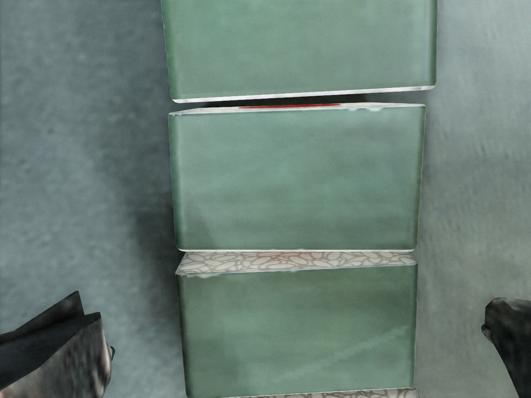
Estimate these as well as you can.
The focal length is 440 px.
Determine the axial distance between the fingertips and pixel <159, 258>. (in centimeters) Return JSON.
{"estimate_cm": 2.6}
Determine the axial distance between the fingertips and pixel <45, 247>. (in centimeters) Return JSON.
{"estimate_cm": 2.7}
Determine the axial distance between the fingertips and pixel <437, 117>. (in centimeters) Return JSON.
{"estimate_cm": 3.3}
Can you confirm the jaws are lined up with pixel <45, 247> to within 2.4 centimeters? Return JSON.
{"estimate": false}
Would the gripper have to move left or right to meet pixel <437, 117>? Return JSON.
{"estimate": "right"}
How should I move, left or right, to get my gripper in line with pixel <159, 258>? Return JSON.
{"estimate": "left"}
